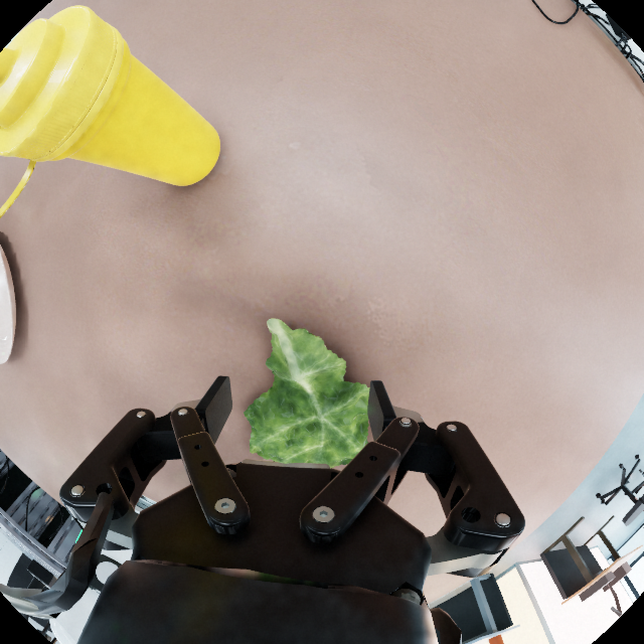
Prompt: For my depth test, please say which of the yellow sauce bottle @ (142, 133) and pixel (332, 370) is the farther object.
Response: Pixel (332, 370).

Prompt: For my depth test, please say which of pixel (118, 195) and pixel (328, 468) is the farther object.
Response: Pixel (118, 195).

Prompt: For my depth test, please say which of pixel (414, 326) and pixel (328, 120) is the farther object.
Response: Pixel (414, 326).

Prompt: depth from camera for pixel (119, 233)
Response: 20.9 centimeters.

Prompt: How far off is pixel (290, 294) from whoever took this picture?
Response: 22.6 centimeters.

